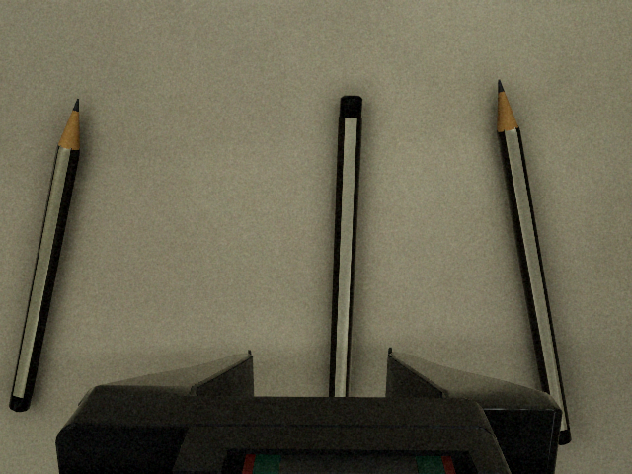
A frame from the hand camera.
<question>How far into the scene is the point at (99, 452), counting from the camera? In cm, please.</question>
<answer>About 10.0 centimetres.</answer>
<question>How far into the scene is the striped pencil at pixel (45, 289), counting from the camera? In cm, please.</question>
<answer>About 22.9 centimetres.</answer>
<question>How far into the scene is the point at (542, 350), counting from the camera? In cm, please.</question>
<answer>About 23.2 centimetres.</answer>
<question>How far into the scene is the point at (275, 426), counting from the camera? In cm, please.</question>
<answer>About 9.9 centimetres.</answer>
